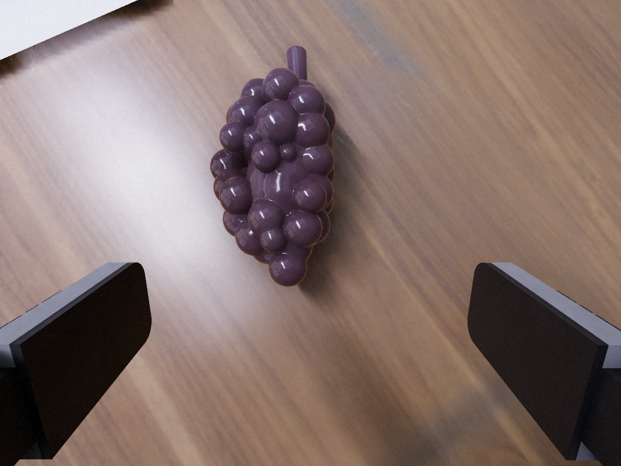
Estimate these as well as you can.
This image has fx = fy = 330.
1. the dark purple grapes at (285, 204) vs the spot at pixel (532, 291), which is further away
dark purple grapes at (285, 204)
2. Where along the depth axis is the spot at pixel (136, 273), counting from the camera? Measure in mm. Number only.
83
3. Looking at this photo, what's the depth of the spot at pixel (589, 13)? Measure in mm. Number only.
246
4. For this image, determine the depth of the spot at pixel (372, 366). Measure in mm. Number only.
212
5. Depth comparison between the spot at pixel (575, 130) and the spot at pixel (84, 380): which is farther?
spot at pixel (575, 130)
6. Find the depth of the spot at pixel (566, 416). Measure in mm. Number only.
55
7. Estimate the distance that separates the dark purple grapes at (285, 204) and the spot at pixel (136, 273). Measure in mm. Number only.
102
